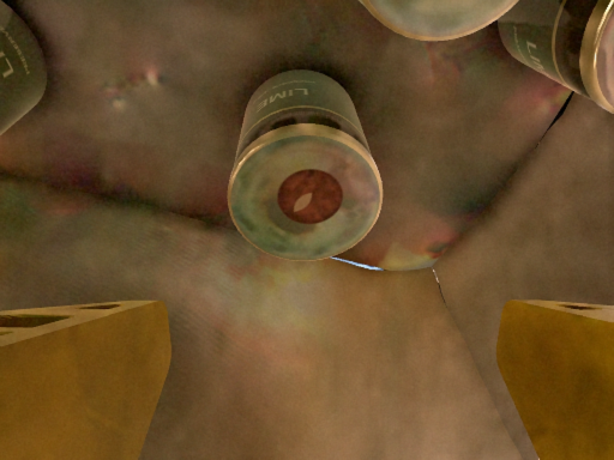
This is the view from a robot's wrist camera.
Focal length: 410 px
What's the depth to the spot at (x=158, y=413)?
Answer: 13.6 centimeters
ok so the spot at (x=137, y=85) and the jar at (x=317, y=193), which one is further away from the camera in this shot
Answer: the spot at (x=137, y=85)
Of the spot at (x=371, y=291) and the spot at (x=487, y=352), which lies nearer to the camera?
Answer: the spot at (x=487, y=352)
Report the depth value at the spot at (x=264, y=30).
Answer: 15.7 centimeters
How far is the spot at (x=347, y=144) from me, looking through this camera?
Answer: 11.7 centimeters
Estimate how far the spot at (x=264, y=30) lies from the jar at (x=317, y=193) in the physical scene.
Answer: 7.4 centimeters
